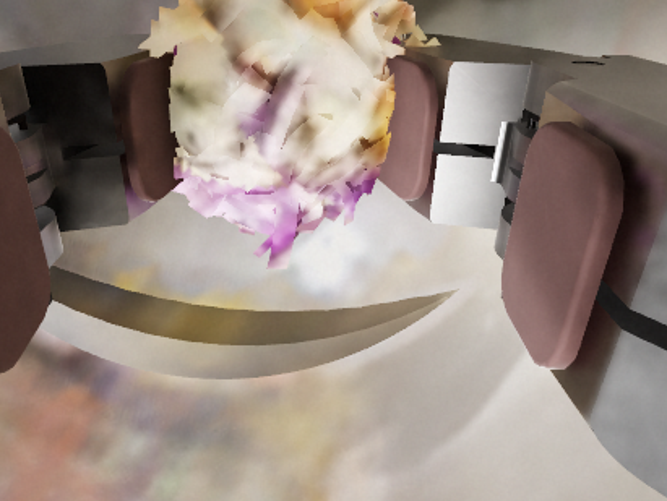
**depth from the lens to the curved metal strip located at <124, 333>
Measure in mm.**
~216 mm

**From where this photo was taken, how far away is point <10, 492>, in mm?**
~198 mm

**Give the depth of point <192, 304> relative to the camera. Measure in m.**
~0.23 m

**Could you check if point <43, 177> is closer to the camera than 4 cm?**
No

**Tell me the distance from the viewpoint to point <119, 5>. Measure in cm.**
~20 cm

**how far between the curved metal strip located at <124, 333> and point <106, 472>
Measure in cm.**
~6 cm

